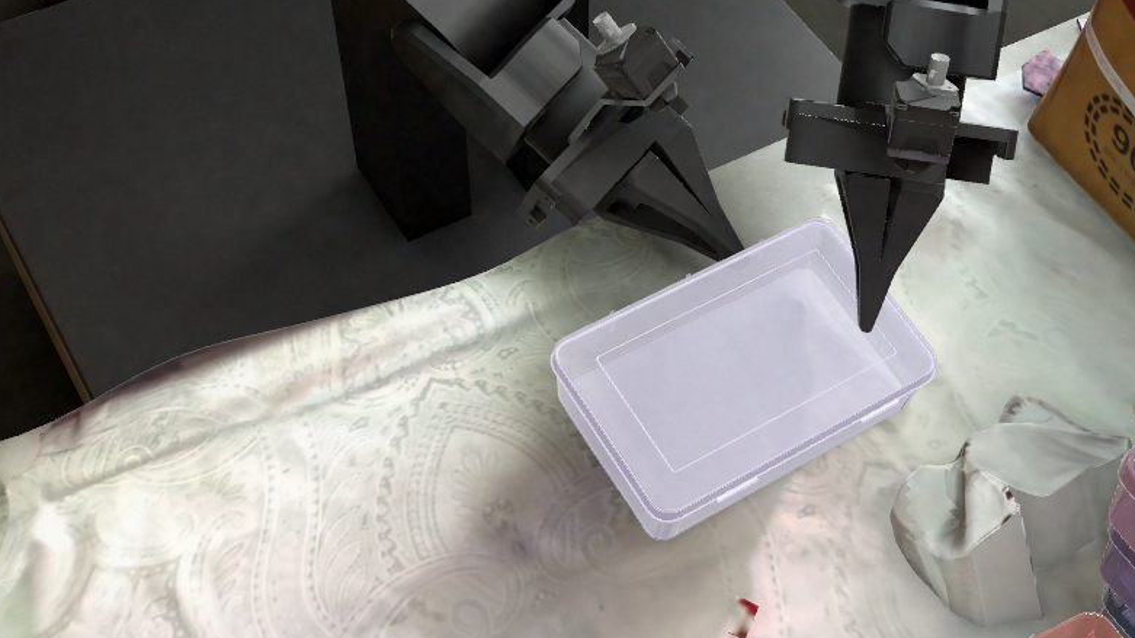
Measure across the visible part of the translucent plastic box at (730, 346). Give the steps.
Real size ≈ 10.4 cm
Edge pixels: (689, 273), (797, 467)
Size in pixels = √((797 − 689)² + (467 − 273)²) = 222 px
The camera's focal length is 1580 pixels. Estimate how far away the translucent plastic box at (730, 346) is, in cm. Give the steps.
Depth = focal length × real size / size in pixels = 1580 × 10.4 / 222 = 74.0 cm
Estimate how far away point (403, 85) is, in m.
0.983
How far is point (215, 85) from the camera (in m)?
1.173
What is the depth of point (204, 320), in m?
1.047
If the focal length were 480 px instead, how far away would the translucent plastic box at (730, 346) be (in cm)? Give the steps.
Depth = focal length × real size / size in pixels = 480 × 10.4 / 222 = 22.5 cm
